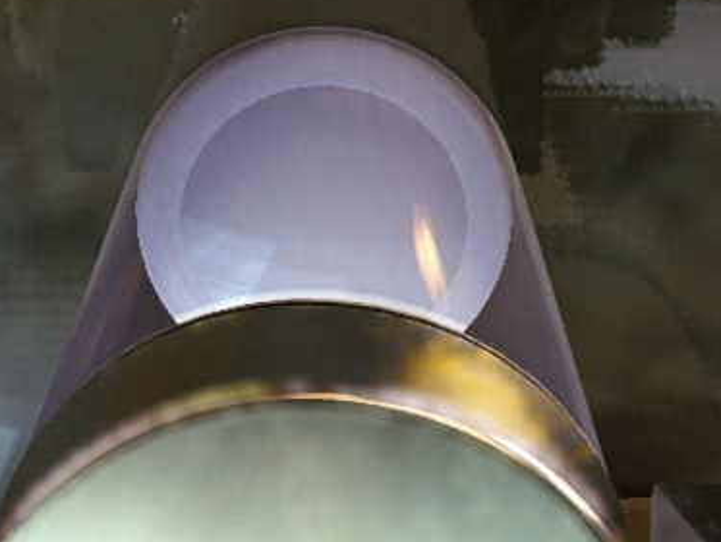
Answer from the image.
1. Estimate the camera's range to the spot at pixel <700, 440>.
About 20.3cm.
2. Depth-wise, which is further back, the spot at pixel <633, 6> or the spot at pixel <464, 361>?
Probably the spot at pixel <633, 6>.
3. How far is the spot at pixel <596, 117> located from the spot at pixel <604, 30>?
Close to 1.0cm.
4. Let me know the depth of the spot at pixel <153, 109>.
The depth is 18.8cm.
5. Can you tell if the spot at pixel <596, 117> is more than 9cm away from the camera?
Yes
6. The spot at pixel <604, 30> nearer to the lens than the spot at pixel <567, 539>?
No
